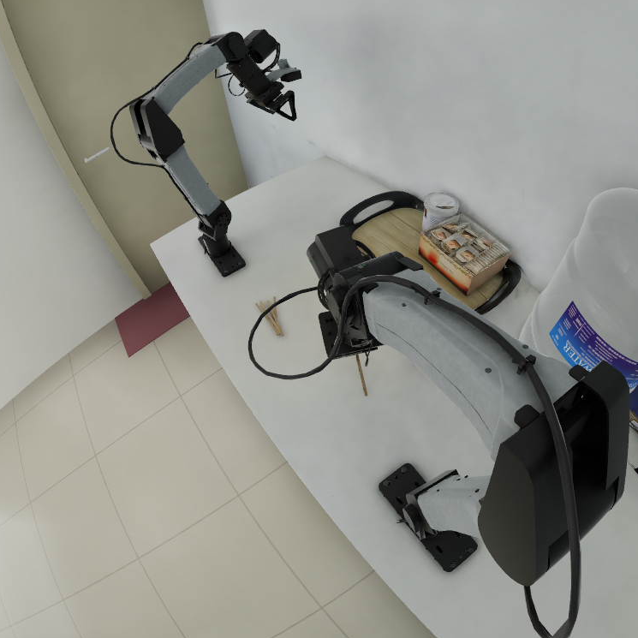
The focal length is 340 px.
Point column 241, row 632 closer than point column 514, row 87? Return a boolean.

false

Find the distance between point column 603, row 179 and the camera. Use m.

roughly 0.448m

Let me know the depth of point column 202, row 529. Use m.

roughly 1.224m

